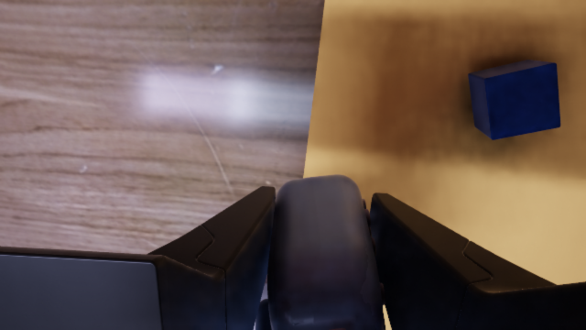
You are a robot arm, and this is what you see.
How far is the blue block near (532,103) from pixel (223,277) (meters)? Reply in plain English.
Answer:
I get 0.141 m.
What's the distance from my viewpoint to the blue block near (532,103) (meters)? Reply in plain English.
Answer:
It's roughly 0.147 m from the lens.
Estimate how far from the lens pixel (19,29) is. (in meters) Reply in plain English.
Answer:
0.200 m from the camera.
